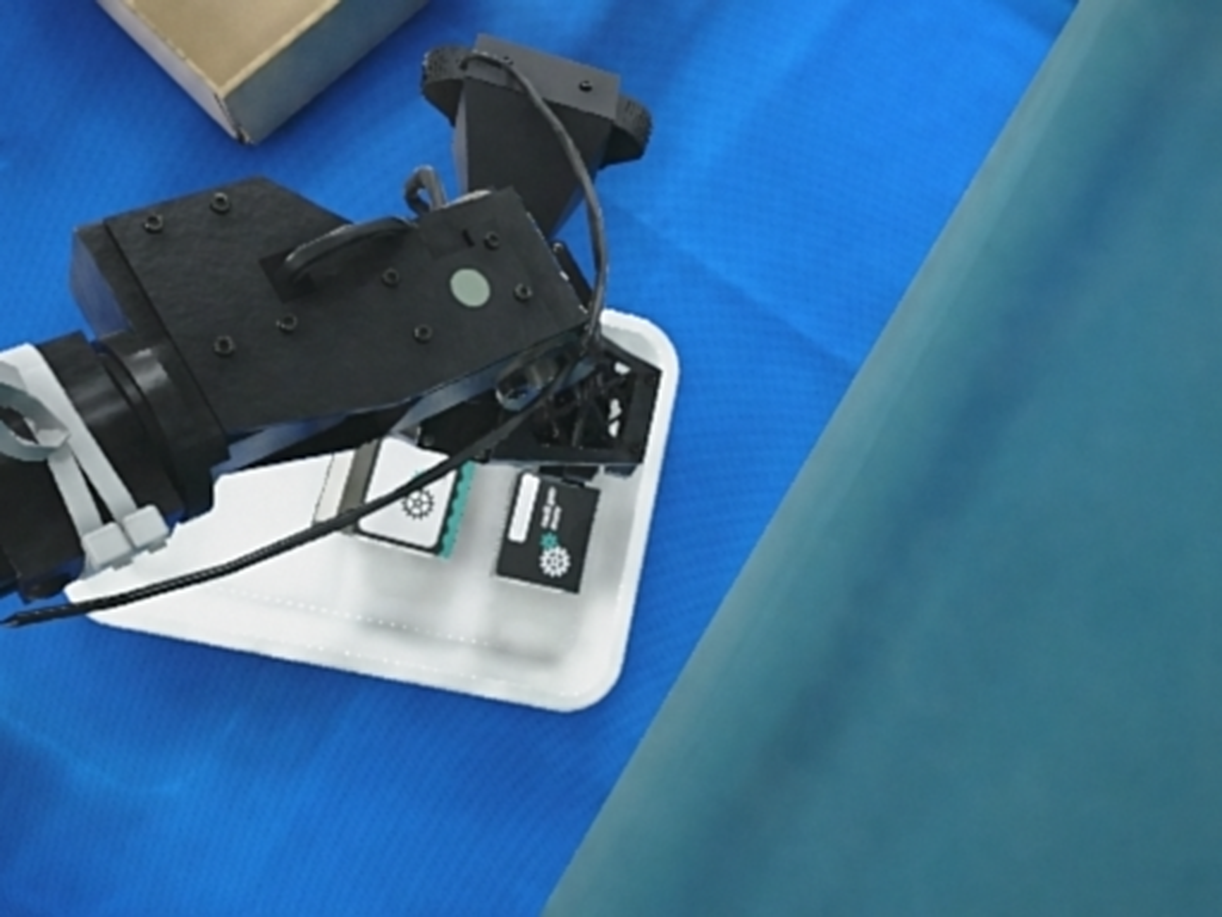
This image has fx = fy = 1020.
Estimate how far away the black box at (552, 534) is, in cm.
54.4
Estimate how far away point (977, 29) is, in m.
0.70
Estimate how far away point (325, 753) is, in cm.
56.4
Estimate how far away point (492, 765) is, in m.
0.58
